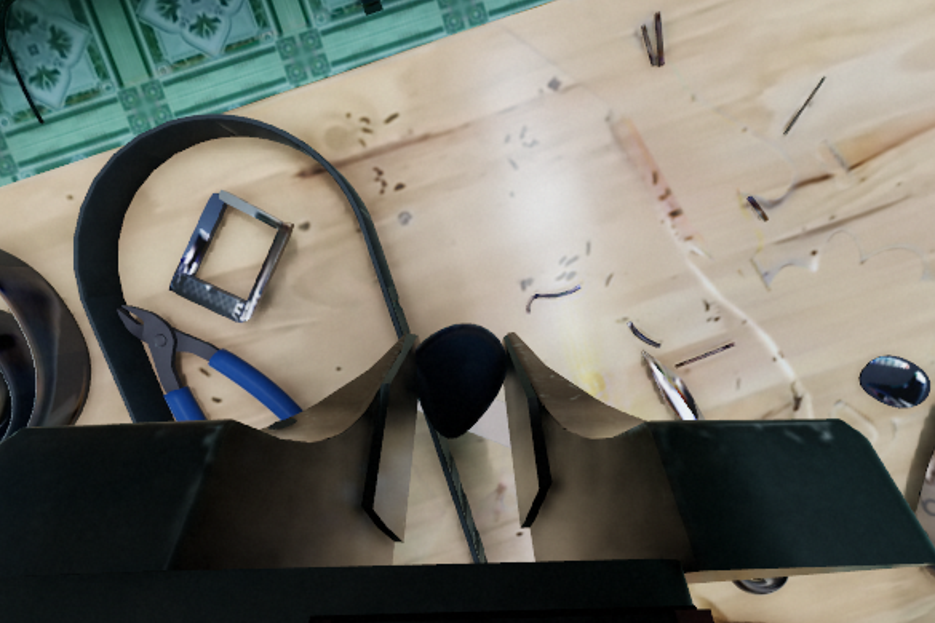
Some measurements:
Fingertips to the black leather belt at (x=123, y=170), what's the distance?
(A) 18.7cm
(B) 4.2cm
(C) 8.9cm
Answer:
A
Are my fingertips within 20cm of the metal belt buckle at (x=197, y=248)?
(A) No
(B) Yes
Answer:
B
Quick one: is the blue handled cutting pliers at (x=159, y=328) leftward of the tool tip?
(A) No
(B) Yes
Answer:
B
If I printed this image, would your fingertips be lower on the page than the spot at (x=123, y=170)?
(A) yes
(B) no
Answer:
A
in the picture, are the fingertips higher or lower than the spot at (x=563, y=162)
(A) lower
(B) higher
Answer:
A
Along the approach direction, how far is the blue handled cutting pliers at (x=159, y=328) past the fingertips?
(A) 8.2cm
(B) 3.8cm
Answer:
B
